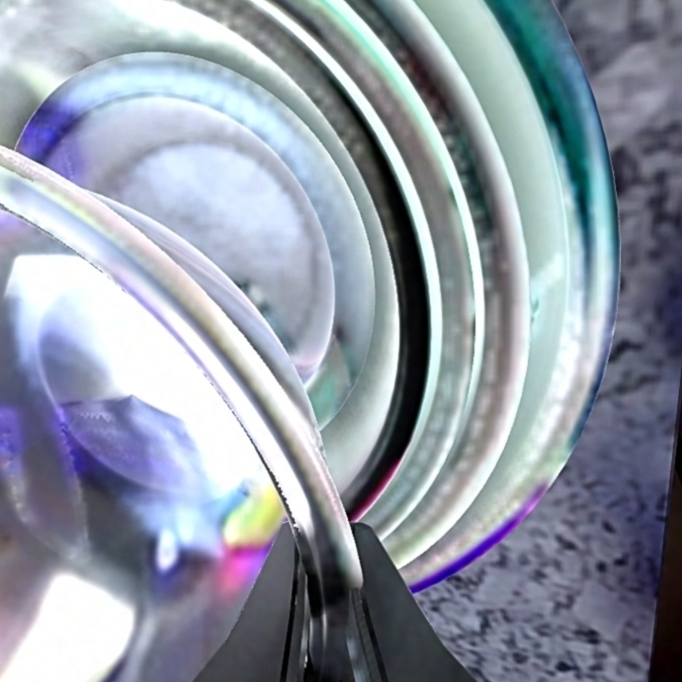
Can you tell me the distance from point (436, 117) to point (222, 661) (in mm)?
106

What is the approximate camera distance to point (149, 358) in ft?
0.46

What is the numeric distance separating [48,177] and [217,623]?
11.8cm

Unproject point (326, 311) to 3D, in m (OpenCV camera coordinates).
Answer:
(-0.005, -0.011, 0.206)

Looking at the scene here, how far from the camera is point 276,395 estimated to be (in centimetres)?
7.4

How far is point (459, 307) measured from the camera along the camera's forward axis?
0.14m

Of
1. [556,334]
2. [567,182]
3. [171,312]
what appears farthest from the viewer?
[556,334]

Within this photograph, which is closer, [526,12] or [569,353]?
[526,12]

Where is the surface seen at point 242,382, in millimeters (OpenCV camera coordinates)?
(-13, 5, 74)

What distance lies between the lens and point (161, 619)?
15.5 cm

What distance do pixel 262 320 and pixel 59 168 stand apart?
147 millimetres

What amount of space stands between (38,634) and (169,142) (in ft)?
0.52

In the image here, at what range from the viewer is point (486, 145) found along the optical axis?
0.12 metres

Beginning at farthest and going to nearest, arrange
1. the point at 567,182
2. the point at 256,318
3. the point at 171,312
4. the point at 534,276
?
the point at 534,276 → the point at 567,182 → the point at 256,318 → the point at 171,312

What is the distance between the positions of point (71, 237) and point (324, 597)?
2.40 inches

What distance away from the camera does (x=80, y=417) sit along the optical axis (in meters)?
0.16

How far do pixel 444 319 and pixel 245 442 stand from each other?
0.06 meters

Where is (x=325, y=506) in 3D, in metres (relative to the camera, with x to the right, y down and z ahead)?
(-0.002, 0.021, 0.079)

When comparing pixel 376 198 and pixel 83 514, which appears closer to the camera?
pixel 376 198

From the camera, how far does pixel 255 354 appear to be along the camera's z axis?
74 millimetres

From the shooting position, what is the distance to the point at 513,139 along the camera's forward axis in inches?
6.48

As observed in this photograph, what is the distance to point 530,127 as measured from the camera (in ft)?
0.48
